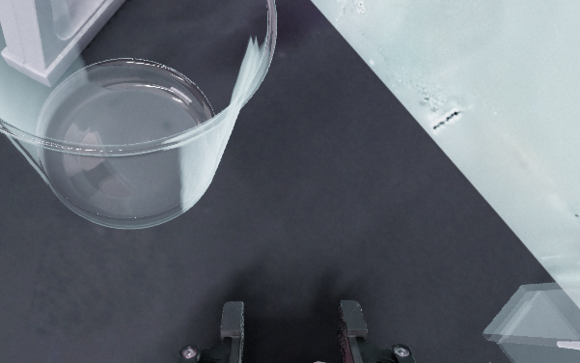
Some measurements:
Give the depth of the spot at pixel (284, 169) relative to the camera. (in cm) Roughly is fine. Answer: About 23cm.
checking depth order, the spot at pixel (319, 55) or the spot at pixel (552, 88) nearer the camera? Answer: The spot at pixel (552, 88).
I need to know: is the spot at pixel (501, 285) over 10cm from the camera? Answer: Yep.
